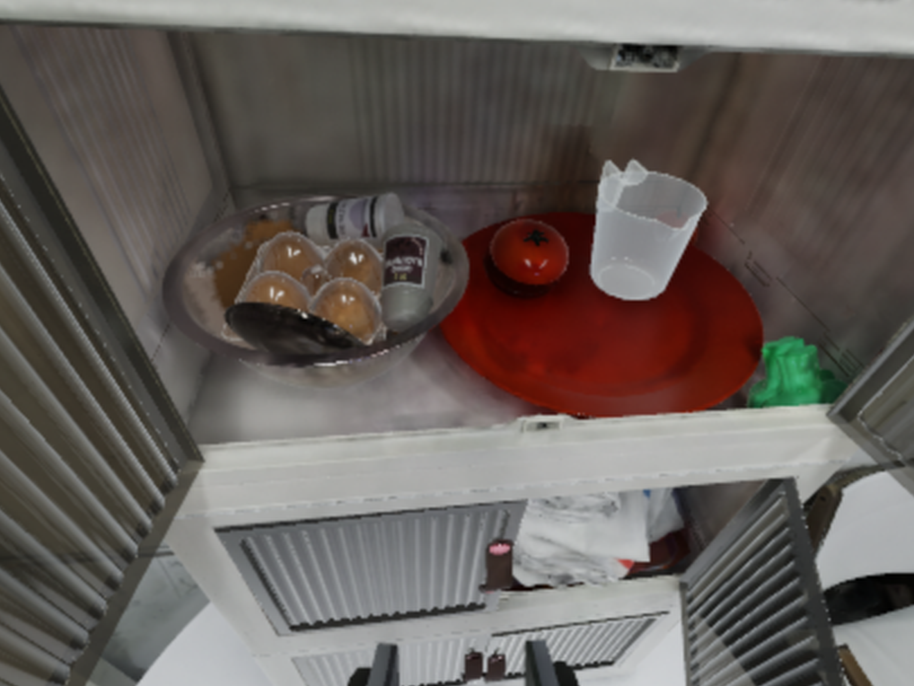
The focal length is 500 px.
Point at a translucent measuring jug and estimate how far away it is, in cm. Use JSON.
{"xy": [669, 206], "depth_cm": 42.7}
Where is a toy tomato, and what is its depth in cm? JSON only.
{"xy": [517, 262], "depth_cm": 41.3}
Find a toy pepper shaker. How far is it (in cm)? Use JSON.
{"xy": [405, 278], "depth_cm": 33.6}
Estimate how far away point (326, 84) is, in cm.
41.1
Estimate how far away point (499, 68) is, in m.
0.420
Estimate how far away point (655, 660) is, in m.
0.724
